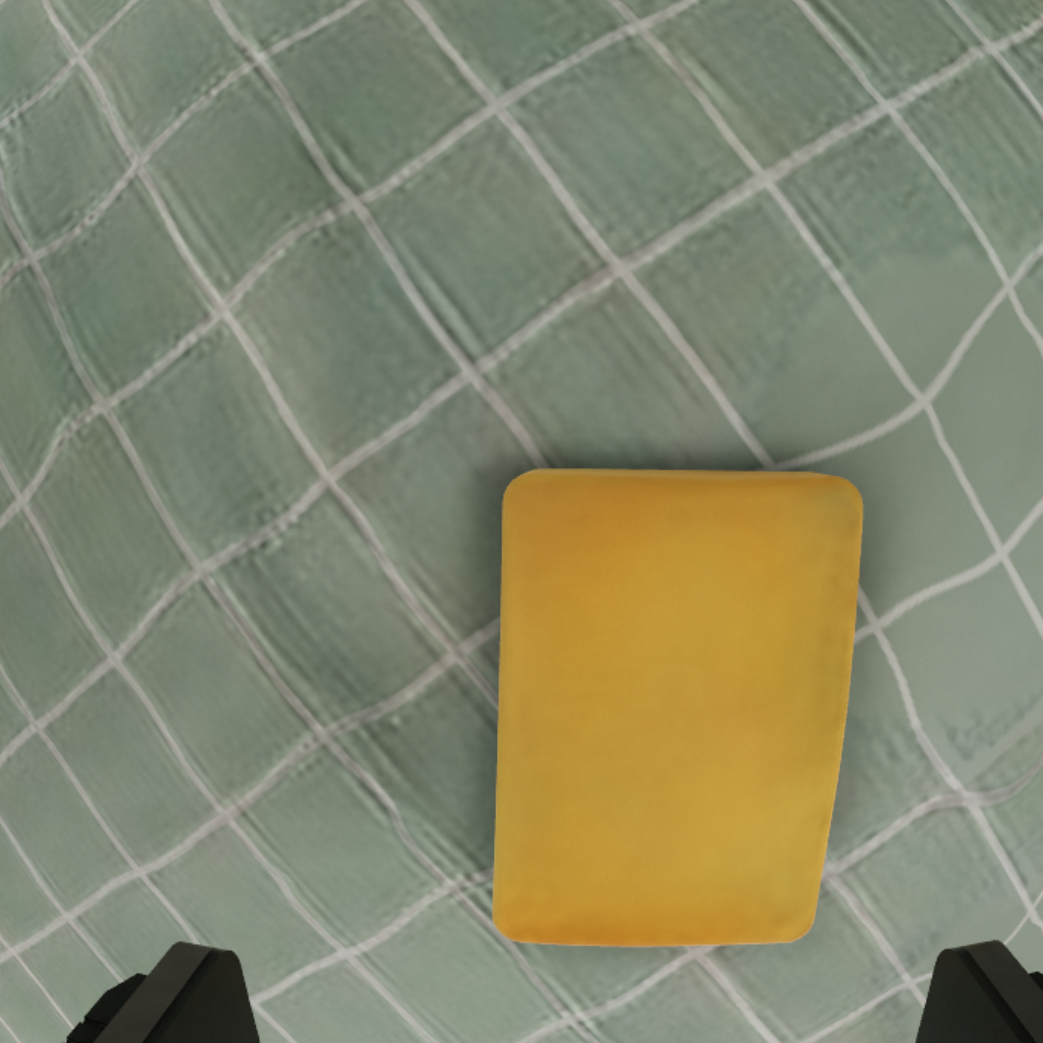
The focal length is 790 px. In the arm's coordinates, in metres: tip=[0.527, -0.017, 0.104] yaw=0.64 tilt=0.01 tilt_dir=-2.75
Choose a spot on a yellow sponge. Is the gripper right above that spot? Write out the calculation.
Yellow sponge: at (726, 670)
Where the gripper would land: (589, 821)
Error right in the picture ≈ 0.024 m
Error up in the picture ≈ 0.029 m
Picture right, in the arm's axes = (cos(yaw), sin(yaw)) = (cos(0.64), sin(0.64)) = (0.802, 0.597)
Picture up, in the arm's axes = (-sin(yaw), cos(yaw)) = (-0.597, 0.802)
Move = error right · picture right + error up · picture up = 0.024 · (0.802, 0.597) + 0.029 · (-0.597, 0.802) = (0.002, 0.038) m
Goal = tip + move = (0.527, -0.017) + (0.002, 0.038) = (0.529, 0.021) m
Distance to move = √(0.002² + 0.038²) = 0.038 m
Lined up (within 0.02 m)? 0.038 ≥ 0.02, so no
